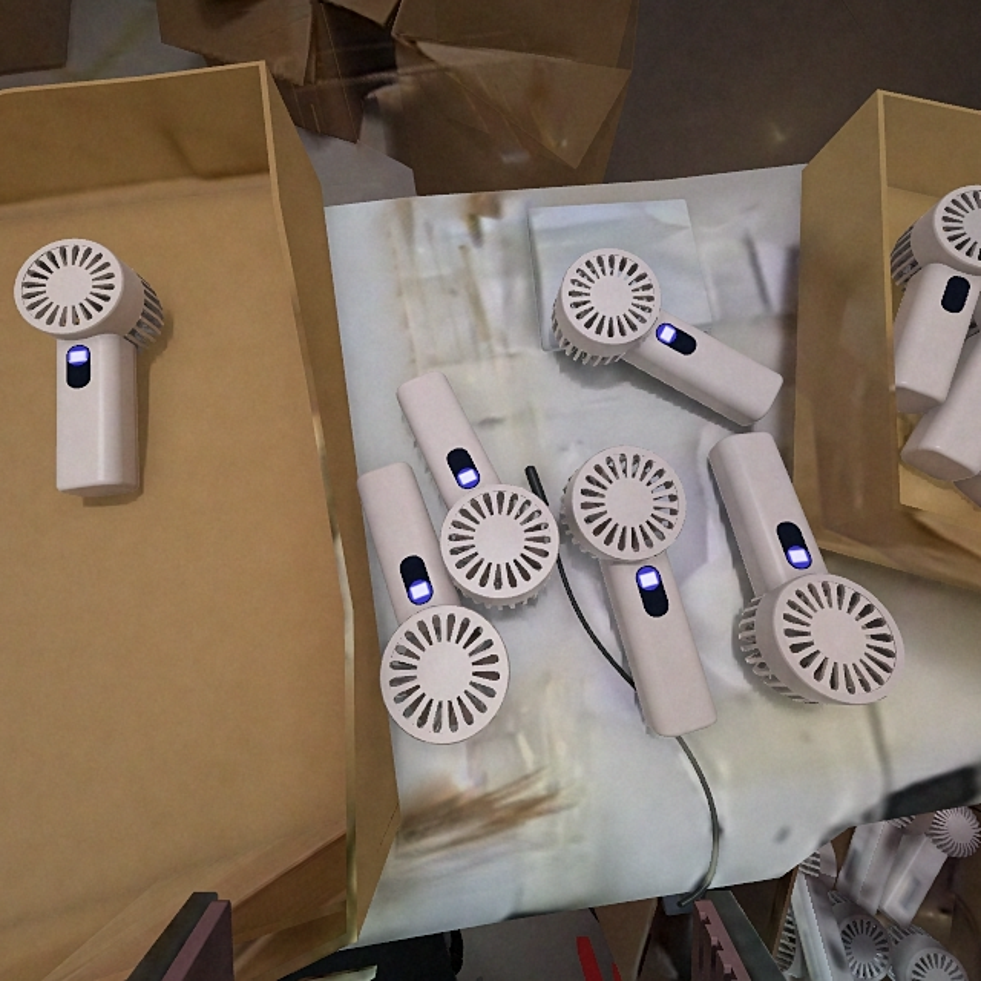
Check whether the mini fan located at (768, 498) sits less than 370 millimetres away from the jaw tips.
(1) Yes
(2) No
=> 1
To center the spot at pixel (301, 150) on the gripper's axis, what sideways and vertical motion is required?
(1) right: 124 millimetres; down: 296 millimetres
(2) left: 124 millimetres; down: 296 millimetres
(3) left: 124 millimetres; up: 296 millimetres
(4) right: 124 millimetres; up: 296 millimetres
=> 3
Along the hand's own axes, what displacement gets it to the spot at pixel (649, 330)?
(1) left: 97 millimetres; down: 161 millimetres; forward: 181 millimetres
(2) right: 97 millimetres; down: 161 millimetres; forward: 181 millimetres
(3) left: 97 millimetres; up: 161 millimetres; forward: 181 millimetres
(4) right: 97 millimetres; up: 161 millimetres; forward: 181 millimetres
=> 4
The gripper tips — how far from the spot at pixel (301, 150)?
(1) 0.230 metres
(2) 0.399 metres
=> 2
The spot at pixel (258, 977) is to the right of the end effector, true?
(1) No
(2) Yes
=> 1
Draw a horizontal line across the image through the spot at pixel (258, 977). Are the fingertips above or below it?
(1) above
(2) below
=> 1
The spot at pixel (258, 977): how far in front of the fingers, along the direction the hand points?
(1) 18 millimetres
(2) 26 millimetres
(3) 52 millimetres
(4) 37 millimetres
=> 3
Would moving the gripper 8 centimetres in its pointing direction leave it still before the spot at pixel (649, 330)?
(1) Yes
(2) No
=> 1
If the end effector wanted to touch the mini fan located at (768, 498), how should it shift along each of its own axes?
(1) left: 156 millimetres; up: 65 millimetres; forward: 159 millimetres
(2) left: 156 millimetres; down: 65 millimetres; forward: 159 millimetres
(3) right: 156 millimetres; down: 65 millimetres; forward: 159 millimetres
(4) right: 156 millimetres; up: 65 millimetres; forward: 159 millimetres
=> 4
